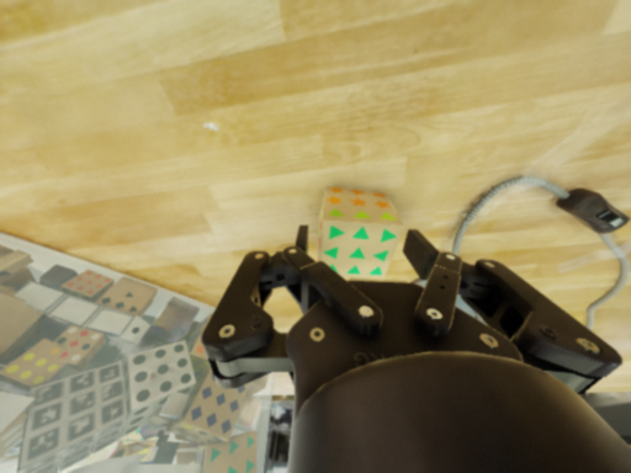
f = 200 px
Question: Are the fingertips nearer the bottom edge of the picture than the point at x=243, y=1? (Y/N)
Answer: Y.

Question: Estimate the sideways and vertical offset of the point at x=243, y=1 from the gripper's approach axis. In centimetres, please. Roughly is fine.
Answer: Left by 7 cm, up by 14 cm.

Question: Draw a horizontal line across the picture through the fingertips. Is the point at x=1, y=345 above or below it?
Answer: Below.

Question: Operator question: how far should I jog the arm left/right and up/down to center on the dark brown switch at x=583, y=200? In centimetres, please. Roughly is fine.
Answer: Right by 19 cm, up by 3 cm.

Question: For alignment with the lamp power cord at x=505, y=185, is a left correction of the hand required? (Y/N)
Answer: N.

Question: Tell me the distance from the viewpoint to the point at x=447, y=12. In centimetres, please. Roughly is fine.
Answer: 11 cm.

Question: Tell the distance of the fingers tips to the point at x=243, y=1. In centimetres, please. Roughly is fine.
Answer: 16 cm.

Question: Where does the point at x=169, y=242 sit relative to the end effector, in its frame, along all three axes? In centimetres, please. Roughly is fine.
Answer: Left by 20 cm, down by 3 cm, forward by 4 cm.

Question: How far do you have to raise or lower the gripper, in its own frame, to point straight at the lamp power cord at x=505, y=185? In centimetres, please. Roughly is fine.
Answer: Up by 4 cm.

